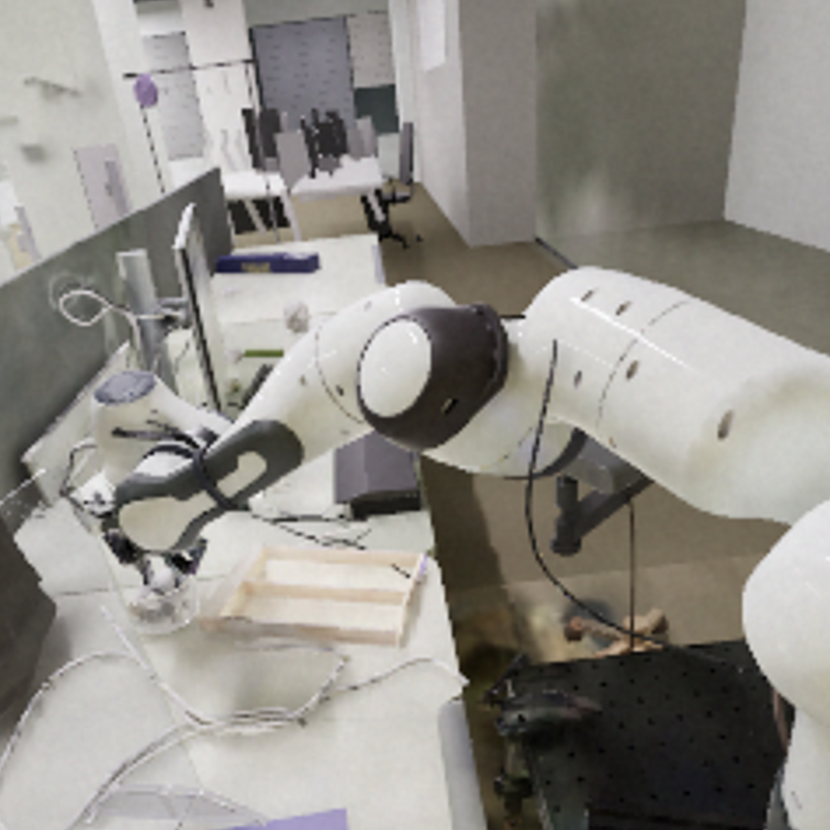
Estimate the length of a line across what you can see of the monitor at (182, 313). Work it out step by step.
True size ≈ 18.3 cm
Edges: (133, 324), (216, 306)
Size in pixels = √((216 - 133)² + (324 - 306)²) = 85 px
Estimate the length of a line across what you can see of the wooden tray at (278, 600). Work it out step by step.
True size ≈ 29.4 cm
Edges: (219, 584), (412, 600)
Size in pixels = √((412 - 219)² + (600 - 584)²) = 194 px
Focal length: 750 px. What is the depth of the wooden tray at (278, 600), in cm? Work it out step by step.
Distance from the camera = focal length · true size / size in pixels = 750 · 29.4 / 194 = 113.7 cm
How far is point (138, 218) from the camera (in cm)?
236.5
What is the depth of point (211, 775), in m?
0.837
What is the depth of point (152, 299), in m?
1.523
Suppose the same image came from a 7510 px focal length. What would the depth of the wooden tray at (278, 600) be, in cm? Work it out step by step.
Distance from the camera = focal length · true size / size in pixels = 7510 · 29.4 / 194 = 1138.1 cm
